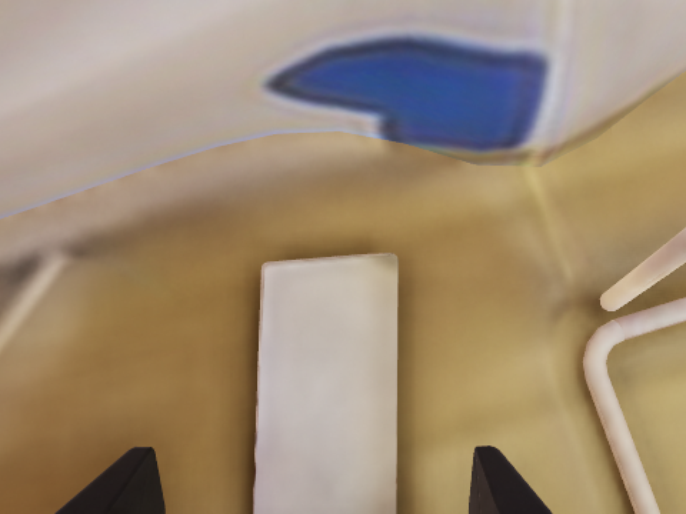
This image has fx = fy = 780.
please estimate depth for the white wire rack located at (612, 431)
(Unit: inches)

Around 5 inches.

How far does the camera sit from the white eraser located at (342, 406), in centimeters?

14 centimeters.

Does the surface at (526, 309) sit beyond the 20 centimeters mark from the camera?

nope

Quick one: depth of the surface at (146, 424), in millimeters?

146 millimeters or so.

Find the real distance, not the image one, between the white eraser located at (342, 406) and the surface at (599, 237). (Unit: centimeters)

Somewhere around 6 centimeters.

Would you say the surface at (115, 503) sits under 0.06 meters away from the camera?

nope

